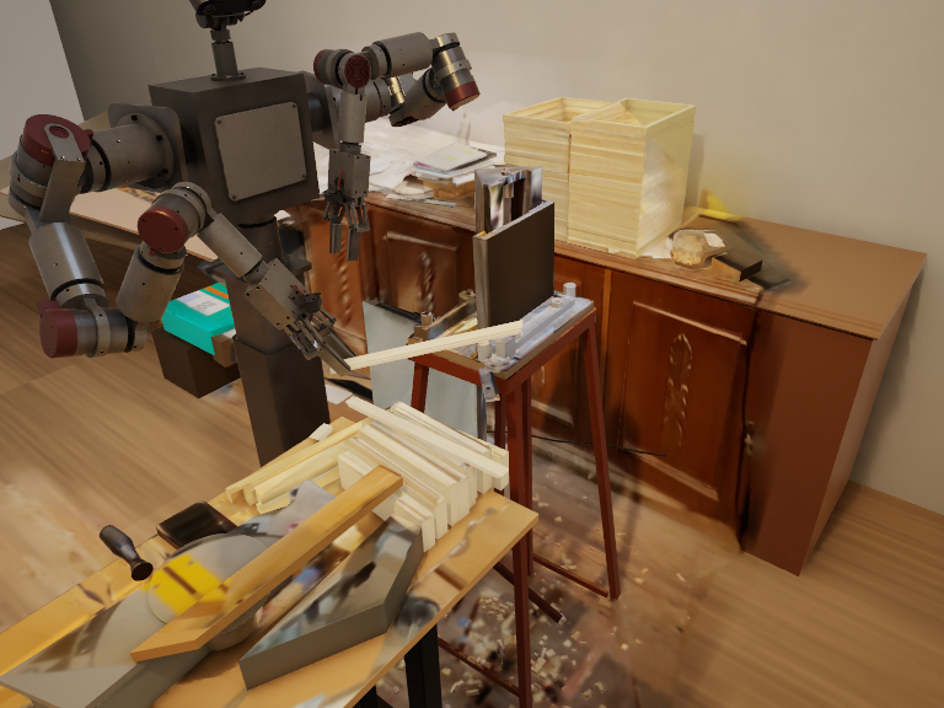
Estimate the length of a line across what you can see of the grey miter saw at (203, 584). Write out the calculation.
Actual size ≈ 15.7 cm
Endpoints: (179, 549), (243, 639)
Size in the image = √((243 - 179)² + (639 - 549)²) = 110 px
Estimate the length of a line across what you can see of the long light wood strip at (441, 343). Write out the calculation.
Actual size ≈ 30.9 cm
Endpoints: (347, 364), (522, 326)
Size in the image = √((522 - 347)² + (364 - 326)²) = 179 px
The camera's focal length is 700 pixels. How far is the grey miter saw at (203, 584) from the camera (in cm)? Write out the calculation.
Depth = focal length × actual size / size in the image = 700 × 15.7 / 110 = 99.9 cm
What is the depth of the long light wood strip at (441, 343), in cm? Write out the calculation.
Depth = focal length × actual size / size in the image = 700 × 30.9 / 179 = 120.8 cm
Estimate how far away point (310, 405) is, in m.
1.841
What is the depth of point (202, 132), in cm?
137.7
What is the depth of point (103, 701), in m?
0.836
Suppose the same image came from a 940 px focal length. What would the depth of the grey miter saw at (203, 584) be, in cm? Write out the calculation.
Depth = focal length × actual size / size in the image = 940 × 15.7 / 110 = 134.2 cm
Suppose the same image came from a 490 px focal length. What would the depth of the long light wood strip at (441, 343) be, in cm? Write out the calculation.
Depth = focal length × actual size / size in the image = 490 × 30.9 / 179 = 84.6 cm
